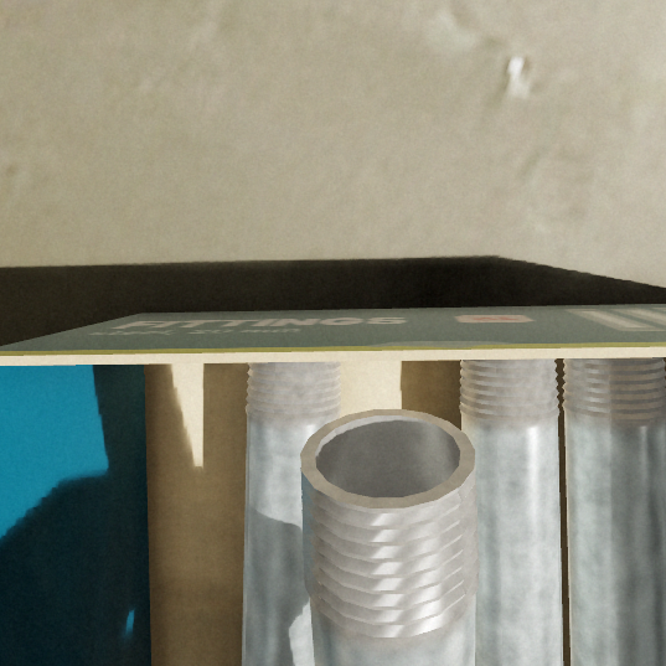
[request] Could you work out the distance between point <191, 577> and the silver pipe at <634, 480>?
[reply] 0.099 m.
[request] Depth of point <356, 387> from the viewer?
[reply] 0.144 m.
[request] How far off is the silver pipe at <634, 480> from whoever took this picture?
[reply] 0.120 m.
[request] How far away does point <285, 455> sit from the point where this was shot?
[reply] 0.127 m.
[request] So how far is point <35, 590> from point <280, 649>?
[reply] 0.049 m.
